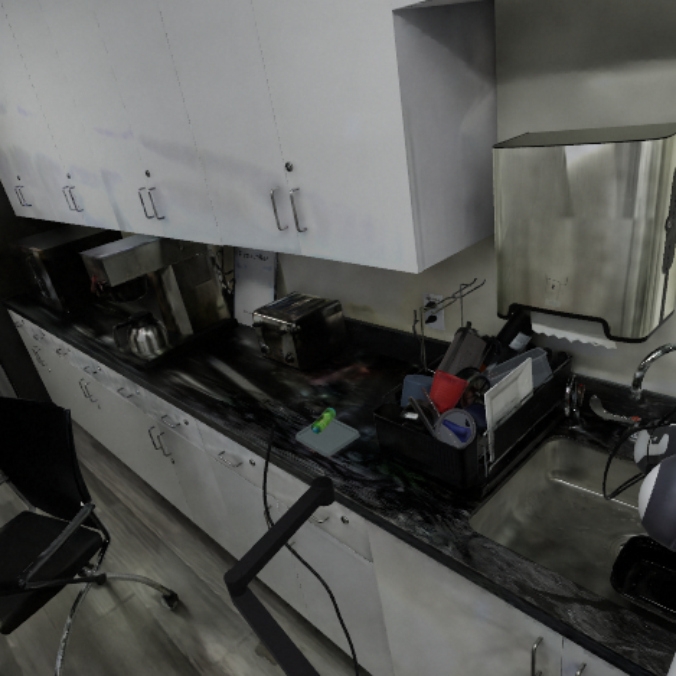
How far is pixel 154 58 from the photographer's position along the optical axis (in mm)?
1625

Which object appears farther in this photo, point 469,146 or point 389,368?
point 389,368

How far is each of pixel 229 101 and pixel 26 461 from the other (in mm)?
1405

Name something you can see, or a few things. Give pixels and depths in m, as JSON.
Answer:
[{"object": "office chair", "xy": [35, 436], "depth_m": 1.837}, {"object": "toaster", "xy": [281, 330], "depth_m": 1.842}, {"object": "wall cupboard door", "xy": [137, 79], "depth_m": 1.742}]

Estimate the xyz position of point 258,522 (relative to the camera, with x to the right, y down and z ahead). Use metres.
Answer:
(-0.270, 0.626, 1.796)

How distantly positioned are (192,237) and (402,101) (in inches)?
40.68

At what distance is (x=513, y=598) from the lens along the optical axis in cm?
96.6

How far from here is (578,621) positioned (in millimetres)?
891

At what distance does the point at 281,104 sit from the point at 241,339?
1103 mm

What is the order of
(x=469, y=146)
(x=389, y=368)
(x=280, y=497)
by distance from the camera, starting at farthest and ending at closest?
1. (x=389, y=368)
2. (x=280, y=497)
3. (x=469, y=146)

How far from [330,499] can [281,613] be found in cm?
155.0

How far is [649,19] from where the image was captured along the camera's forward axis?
40.65 inches

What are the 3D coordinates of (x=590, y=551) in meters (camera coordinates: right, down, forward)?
(0.558, 0.477, 1.190)

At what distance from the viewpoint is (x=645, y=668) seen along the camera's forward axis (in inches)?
31.73

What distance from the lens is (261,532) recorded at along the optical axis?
1.816 meters

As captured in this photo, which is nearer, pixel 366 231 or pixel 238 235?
pixel 366 231

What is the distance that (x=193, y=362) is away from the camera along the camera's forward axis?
2.108 m

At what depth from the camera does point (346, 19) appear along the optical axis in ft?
3.604
